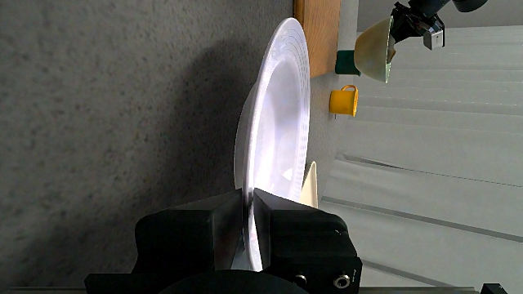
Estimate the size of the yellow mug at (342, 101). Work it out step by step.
True size: about 9.0 cm
Endpoints: (341, 114), (345, 85)
Size in the image = sqrt((345 - 341)^2 + (114 - 85)^2) = 29 px
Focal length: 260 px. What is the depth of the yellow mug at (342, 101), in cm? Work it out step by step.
Depth = focal length * true size / size in the image = 260 * 9.0 / 29 = 80.7 cm
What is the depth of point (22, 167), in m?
0.12
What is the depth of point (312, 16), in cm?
43.5
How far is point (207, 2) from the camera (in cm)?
21.5
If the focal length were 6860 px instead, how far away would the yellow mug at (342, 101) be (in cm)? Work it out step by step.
Depth = focal length * true size / size in the image = 6860 * 9.0 / 29 = 2129.0 cm
